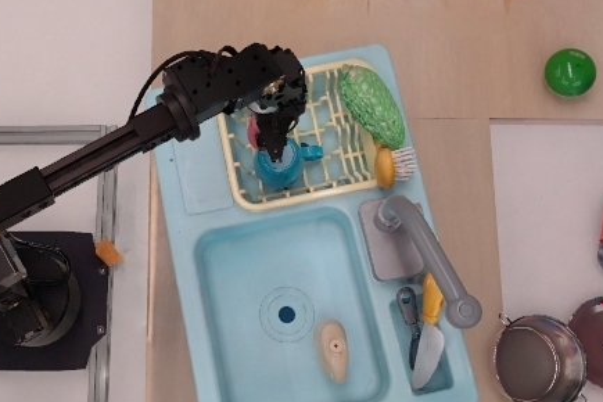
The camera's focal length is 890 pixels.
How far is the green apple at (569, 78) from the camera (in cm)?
99.9
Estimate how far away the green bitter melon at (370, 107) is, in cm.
93.2
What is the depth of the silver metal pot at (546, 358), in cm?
90.8
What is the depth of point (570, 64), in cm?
101.2
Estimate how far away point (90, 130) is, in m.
1.070
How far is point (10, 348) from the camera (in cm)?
100.5
